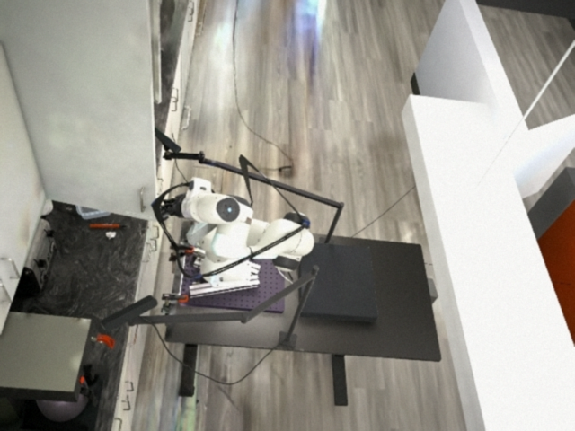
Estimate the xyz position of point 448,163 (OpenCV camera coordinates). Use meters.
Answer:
(0.239, -0.077, 0.808)

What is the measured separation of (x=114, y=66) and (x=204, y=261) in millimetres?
1098

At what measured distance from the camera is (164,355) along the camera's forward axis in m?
2.98

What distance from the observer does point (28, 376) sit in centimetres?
152.2

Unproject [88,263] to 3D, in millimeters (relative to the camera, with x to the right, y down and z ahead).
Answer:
(-828, 200, 2268)

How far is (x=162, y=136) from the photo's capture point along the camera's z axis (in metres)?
2.37

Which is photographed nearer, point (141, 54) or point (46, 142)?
point (141, 54)

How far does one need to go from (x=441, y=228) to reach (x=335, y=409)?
245.4 cm

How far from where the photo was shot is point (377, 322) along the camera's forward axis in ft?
8.05

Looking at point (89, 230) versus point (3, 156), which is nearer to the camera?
point (3, 156)

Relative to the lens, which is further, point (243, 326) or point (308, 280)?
point (243, 326)

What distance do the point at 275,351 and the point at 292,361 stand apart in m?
0.11

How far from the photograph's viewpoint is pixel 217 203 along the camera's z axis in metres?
1.50

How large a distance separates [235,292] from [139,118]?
3.561ft

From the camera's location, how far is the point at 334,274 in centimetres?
250.9

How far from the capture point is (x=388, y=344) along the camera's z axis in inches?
94.35

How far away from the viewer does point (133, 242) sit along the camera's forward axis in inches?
93.10

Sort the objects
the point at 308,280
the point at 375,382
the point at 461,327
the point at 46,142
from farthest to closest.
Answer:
1. the point at 375,382
2. the point at 308,280
3. the point at 46,142
4. the point at 461,327

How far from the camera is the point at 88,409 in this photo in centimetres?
189.9

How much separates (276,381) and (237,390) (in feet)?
0.72

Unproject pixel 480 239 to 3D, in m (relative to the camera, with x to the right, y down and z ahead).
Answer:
(0.257, 0.032, 0.727)

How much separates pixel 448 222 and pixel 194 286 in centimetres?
173.8

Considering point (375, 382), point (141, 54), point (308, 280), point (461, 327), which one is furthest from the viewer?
point (375, 382)
